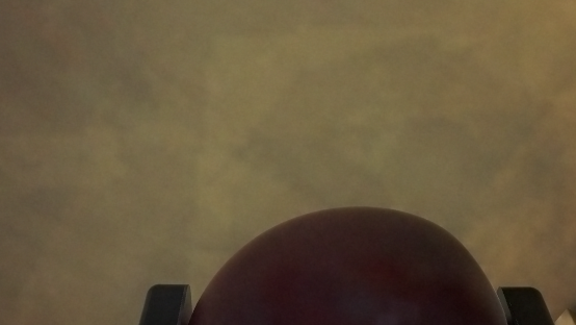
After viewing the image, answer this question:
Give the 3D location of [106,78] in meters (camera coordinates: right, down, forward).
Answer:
(-0.043, -0.020, 0.222)

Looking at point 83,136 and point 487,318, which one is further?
point 83,136

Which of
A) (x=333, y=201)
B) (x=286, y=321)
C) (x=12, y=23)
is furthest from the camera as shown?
(x=333, y=201)

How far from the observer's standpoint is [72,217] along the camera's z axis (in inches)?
9.36

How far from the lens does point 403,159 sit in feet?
0.762

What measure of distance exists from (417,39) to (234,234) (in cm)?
6.9

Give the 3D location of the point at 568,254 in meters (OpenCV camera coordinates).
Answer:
(0.074, 0.024, 0.245)

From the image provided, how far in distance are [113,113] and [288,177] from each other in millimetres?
46

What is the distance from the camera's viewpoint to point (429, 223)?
5.63 inches

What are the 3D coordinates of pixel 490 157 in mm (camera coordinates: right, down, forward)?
(51, -1, 232)

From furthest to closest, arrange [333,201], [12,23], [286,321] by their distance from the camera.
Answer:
1. [333,201]
2. [12,23]
3. [286,321]

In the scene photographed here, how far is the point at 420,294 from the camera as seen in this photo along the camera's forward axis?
12.7 centimetres

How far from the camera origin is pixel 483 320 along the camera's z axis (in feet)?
0.427

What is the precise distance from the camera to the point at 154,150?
230 mm

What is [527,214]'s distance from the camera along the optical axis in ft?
0.785

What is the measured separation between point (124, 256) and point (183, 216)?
20 millimetres

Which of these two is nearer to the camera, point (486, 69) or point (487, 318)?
point (487, 318)

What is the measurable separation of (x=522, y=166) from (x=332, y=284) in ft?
0.394

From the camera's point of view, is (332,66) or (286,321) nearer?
(286,321)

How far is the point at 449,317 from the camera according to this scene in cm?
12.7

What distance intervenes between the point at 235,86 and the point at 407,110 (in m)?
0.042

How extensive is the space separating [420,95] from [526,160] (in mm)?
33

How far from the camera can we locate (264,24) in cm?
21.7
